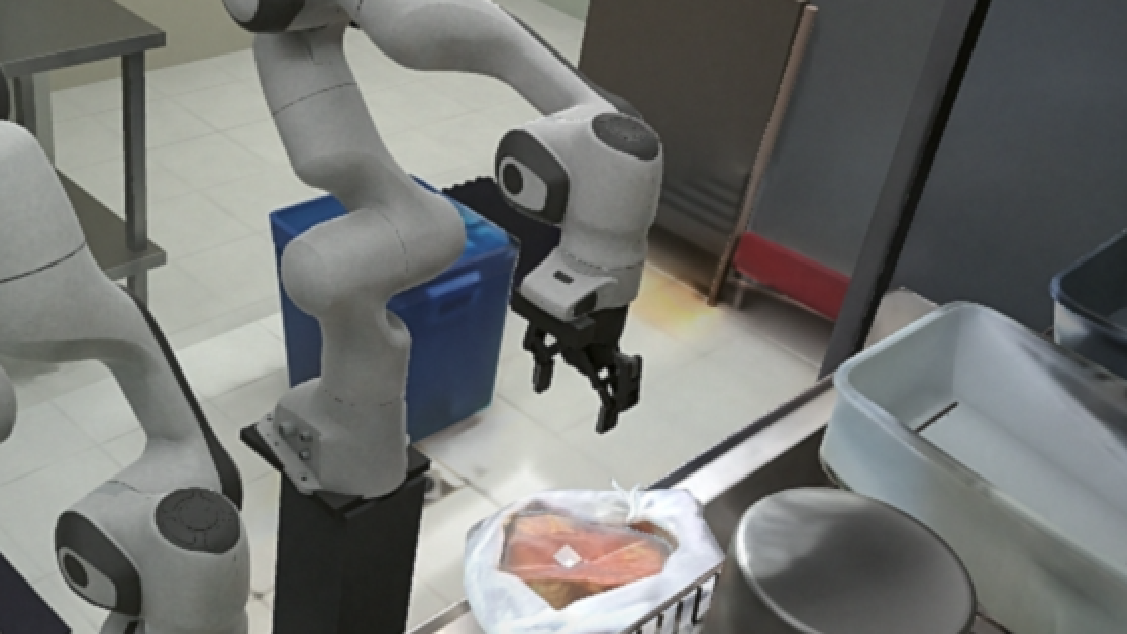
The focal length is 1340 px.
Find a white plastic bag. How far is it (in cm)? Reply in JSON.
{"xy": [693, 544], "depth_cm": 157.3}
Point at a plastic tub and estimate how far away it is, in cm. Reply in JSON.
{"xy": [1045, 418], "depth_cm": 127.7}
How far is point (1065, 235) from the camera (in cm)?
194.0
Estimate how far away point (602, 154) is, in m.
1.261
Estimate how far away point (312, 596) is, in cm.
188.0
